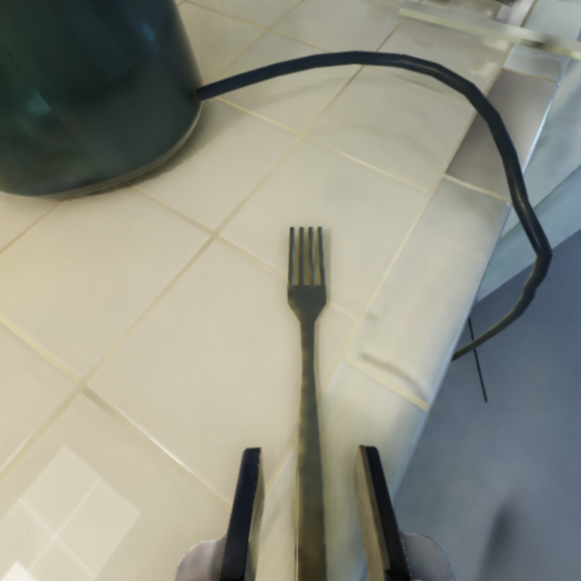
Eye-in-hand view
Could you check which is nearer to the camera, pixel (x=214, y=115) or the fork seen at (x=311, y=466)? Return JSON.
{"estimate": "fork seen at (x=311, y=466)"}

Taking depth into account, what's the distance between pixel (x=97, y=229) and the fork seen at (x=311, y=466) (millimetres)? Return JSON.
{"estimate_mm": 190}

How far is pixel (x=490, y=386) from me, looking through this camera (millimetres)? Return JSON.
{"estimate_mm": 977}

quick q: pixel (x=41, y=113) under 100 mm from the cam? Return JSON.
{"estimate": false}

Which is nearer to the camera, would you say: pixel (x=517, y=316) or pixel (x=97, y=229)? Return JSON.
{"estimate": "pixel (x=97, y=229)"}

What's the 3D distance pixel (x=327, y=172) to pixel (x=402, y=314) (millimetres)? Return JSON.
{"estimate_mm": 115}

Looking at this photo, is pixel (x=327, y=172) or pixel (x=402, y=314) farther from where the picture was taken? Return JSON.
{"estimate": "pixel (x=327, y=172)"}

